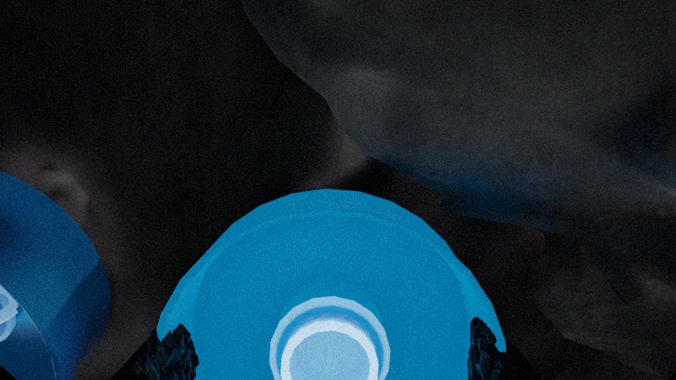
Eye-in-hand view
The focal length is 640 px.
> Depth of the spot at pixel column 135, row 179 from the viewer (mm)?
129 mm
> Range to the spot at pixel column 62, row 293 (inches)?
5 in
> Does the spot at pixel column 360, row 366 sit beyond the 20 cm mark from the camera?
No
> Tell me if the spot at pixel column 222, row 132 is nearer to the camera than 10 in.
Yes
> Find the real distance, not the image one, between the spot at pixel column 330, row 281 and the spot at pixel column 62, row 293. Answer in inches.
2 in
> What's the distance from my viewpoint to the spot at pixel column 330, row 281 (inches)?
5 in
